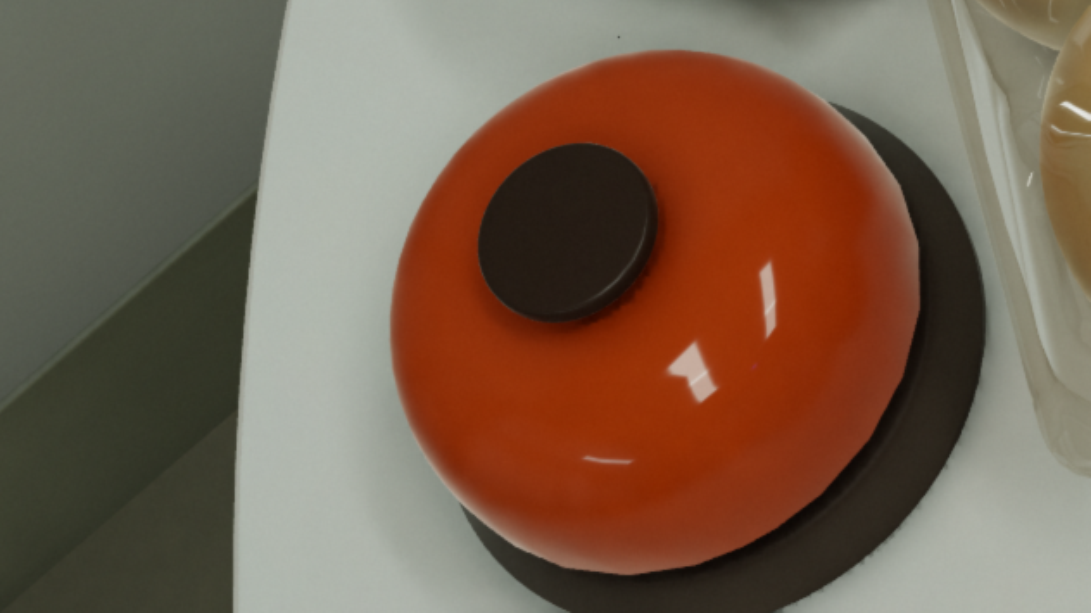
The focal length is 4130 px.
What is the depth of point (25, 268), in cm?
139.3
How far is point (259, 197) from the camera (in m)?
0.569
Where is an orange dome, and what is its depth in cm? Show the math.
Pixel: (743, 432)
Endpoints: (390, 331), (985, 331)
Apparent span = 985 - 390 = 595 px
Real span ≈ 7.2 cm
Distance = focal length * real span / apparent span = 4130 * 7.2 / 595 = 50.0 cm
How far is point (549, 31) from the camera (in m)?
0.557
